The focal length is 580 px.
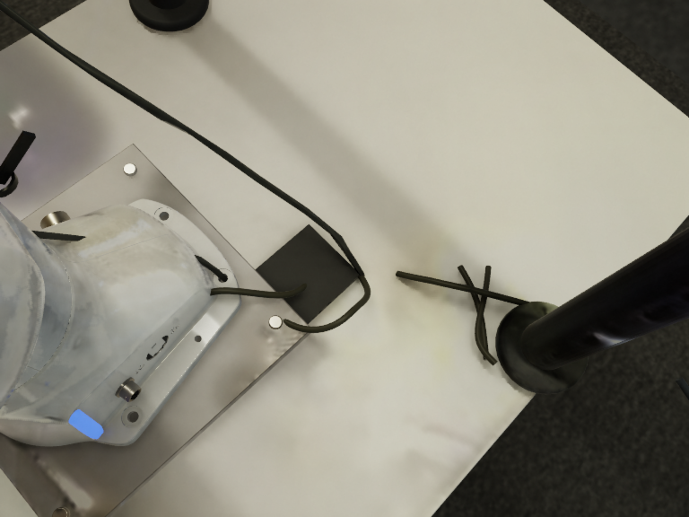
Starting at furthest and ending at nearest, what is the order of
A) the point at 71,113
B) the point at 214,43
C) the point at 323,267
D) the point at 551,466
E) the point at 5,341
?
the point at 551,466 → the point at 214,43 → the point at 71,113 → the point at 323,267 → the point at 5,341

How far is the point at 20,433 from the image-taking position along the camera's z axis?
42.6cm

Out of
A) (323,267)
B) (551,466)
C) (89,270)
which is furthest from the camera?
(551,466)

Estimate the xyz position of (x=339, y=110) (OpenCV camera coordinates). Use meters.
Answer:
(-0.005, -0.155, 0.604)

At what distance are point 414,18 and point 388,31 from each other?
0.038 meters

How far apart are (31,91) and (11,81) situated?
0.024m

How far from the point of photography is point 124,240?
42.5 cm

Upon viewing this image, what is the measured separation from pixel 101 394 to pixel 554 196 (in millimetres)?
460

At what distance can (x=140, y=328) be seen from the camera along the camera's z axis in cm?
40.7

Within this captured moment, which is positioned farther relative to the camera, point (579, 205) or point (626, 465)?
point (626, 465)

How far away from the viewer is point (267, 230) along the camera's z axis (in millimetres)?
550

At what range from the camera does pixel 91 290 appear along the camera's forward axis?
379mm

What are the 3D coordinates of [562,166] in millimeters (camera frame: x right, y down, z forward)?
(231, -97, 608)

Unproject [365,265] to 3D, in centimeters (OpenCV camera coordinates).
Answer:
(2.0, 0.6, 54.8)

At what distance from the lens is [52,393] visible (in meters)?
0.368

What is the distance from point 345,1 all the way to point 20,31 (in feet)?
3.831

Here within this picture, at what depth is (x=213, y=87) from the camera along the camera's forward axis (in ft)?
1.963

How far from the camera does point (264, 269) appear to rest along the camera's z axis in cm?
52.7

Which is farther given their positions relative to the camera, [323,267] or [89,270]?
[323,267]

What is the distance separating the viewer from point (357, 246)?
1.816ft

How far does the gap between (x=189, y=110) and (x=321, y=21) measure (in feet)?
0.601

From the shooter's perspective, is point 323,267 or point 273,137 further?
point 273,137

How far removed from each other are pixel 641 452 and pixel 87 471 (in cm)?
114.9
